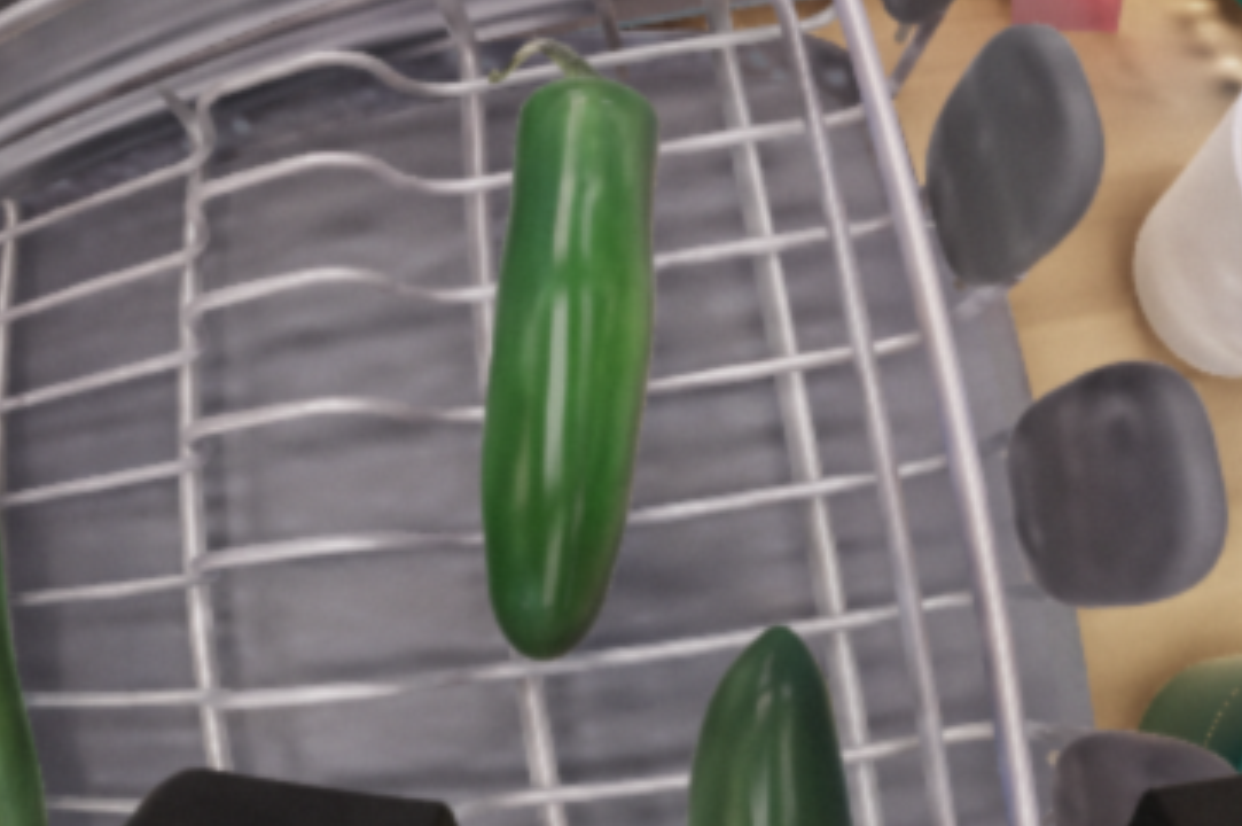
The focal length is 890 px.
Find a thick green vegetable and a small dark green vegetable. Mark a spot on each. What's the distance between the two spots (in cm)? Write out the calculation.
Thick green vegetable: pixel (603, 345), depth ≈ 17.8 cm
Small dark green vegetable: pixel (751, 734), depth ≈ 12.7 cm
Difference in the image plane ≈ 6.8 cm
Depth difference = 17.8 - 12.7 = 5.1 cm
Straight-line distance = √(difference in the image plane² + depth difference²) = √(6.8² + 5.1²) = 8.5 cm
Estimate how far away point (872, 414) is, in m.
0.168
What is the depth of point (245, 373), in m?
0.235
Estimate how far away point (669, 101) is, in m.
0.256
